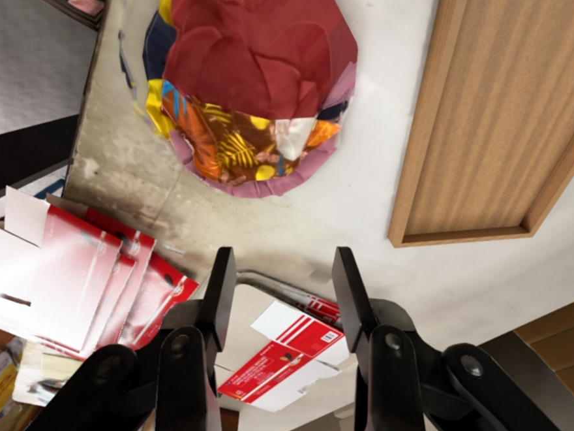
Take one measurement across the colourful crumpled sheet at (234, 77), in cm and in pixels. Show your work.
True span ≈ 20.2 cm
Endpoints: (146, 77), (356, 77)
Span in the image = 356 − 146 = 210 px
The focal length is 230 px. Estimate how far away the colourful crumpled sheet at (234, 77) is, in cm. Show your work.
Depth = focal length × true span ÷ span in the image = 230 × 20.2 ÷ 210 = 22.1 cm
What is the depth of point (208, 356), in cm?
7.3
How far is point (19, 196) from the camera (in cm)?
27.2
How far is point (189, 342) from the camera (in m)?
0.066
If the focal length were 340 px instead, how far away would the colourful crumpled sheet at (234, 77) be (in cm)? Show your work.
Depth = focal length × true span ÷ span in the image = 340 × 20.2 ÷ 210 = 32.7 cm
